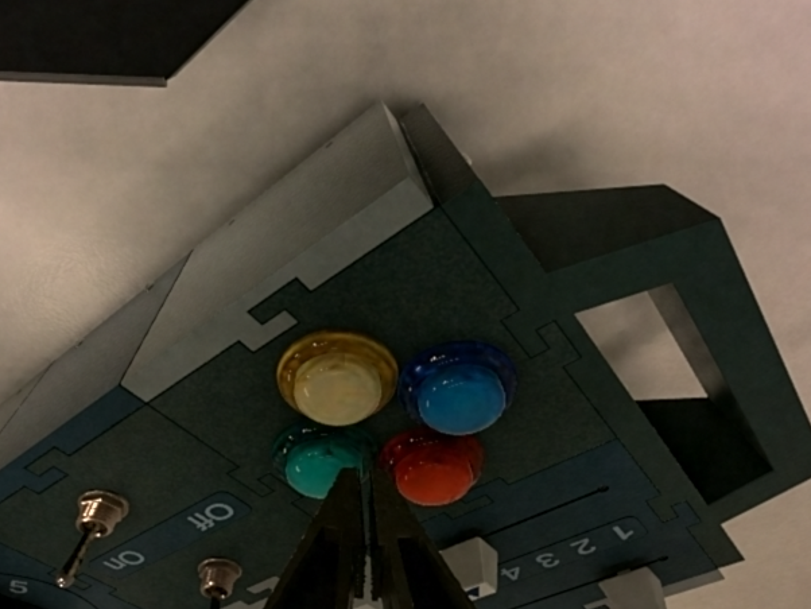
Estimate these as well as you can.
Along the line the hand is pointing, how far ahead of the fingertips does the surface at 431,387 lie?
-> 1.4 cm
How far in front of the tool tip does the surface at 676,425 sit along the approach axis, ignoring sideways offset?
(a) 7.5 cm
(b) 10.9 cm
(c) 5.1 cm
-> (c) 5.1 cm
The surface at 431,387 relative to the end effector axis, up/down, as seen from the wrist camera?
-> 0.6 cm up
Lateral shift needed to align the end effector with the surface at 676,425?
(a) 12.6 cm to the right
(b) 12.6 cm to the left
-> (a) 12.6 cm to the right
In which direction and by how much should the end effector translate sideways to align with the surface at 431,387?
-> 1.8 cm to the right
